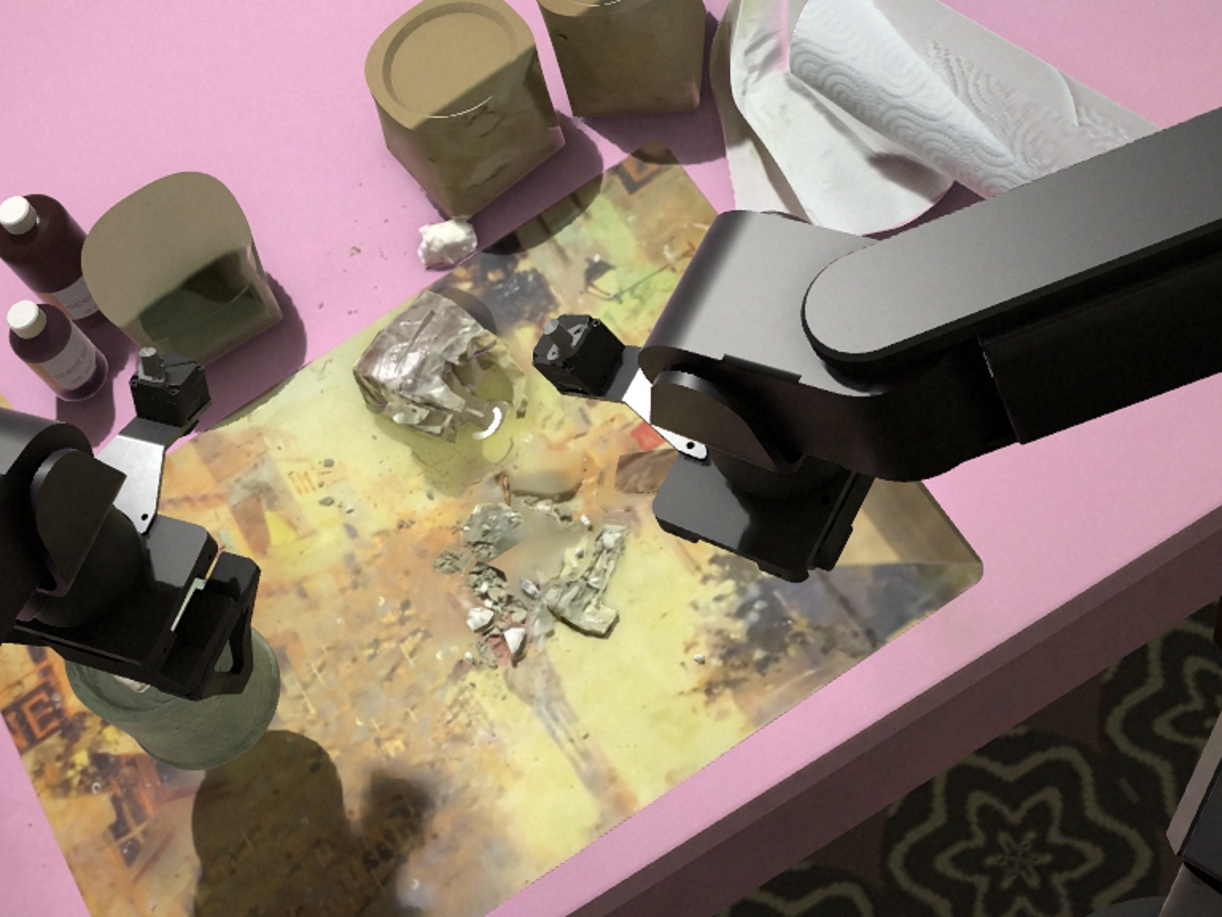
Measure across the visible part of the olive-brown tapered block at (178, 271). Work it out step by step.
Actual size: about 10.6 cm
Endpoints: (131, 194), (228, 353)
Size in pixels = sqrt((228 - 131)^2 + (353 - 194)^2) = 186 px
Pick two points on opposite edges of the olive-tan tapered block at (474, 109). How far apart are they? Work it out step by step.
Actual size: about 11.4 cm
Endpoints: (402, 14), (525, 175)
Size in pixels = sqrt((525 - 402)^2 + (175 - 14)^2) = 203 px
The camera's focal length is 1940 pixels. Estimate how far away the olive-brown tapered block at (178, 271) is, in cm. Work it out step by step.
Distance from the camera = focal length * actual size / size in pixels = 1940 * 10.6 / 186 = 110.6 cm
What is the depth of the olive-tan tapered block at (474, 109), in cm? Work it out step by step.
Distance from the camera = focal length * actual size / size in pixels = 1940 * 11.4 / 203 = 108.9 cm
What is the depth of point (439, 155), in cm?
108.3
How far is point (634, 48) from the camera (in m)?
1.082
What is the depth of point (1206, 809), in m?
0.597
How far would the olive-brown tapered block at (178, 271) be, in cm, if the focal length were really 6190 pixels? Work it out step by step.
Distance from the camera = focal length * actual size / size in pixels = 6190 * 10.6 / 186 = 352.8 cm
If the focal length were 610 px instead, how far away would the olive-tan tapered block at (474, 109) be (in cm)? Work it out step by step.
Distance from the camera = focal length * actual size / size in pixels = 610 * 11.4 / 203 = 34.3 cm
